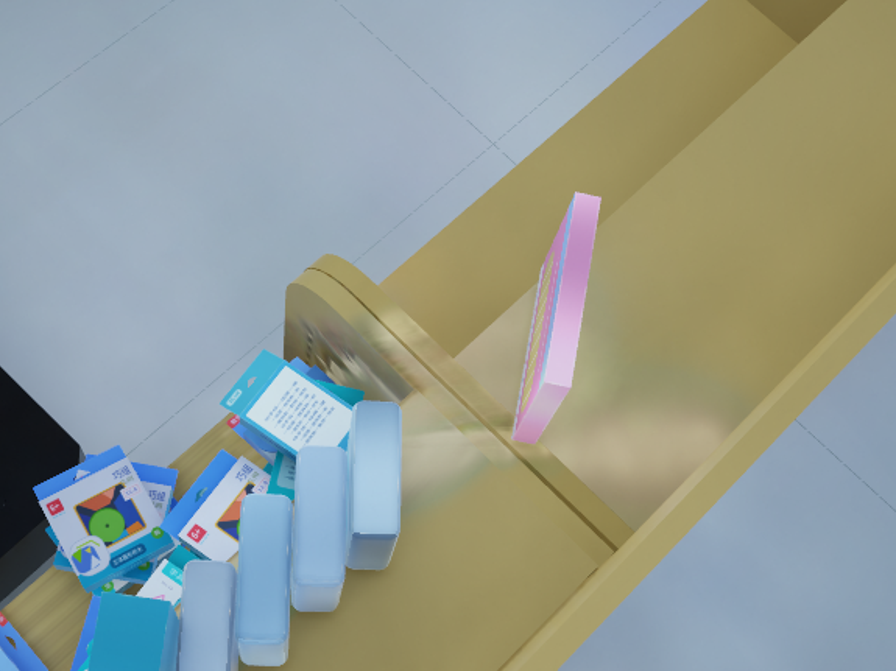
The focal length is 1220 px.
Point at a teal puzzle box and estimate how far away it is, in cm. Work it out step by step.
Location: (95, 514)
Edge pixels: (59, 540), (148, 494)
Apparent span = √((148 - 59)² + (540 - 494)²) = 100 px
Real span ≈ 11.4 cm
Distance = focal length · real span / apparent span = 1220 · 11.4 / 100 = 139.1 cm
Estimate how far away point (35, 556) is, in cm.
232.9
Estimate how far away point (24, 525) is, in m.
2.210
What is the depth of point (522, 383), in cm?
126.1
